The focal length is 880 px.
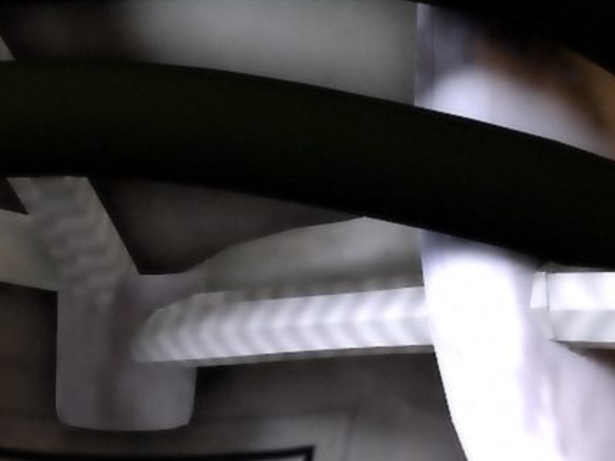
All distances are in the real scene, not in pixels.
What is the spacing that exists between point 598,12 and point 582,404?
0.057ft

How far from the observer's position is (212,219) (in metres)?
0.058

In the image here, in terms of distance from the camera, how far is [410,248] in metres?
0.054

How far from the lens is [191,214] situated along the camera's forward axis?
0.057 m

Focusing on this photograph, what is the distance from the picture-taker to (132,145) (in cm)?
3.4

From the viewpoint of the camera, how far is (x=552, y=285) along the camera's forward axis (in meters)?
0.041

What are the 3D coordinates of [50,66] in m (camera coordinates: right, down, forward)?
(-0.010, -0.007, 0.035)

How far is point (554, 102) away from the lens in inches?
1.72

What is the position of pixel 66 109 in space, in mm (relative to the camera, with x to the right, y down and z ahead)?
(-9, -5, 34)

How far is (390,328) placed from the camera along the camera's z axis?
4.5 cm

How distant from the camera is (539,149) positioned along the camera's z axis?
0.039 m

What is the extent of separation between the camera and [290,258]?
0.189 ft

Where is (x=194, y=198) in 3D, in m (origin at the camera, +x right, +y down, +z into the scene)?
(-0.007, -0.002, 0.057)
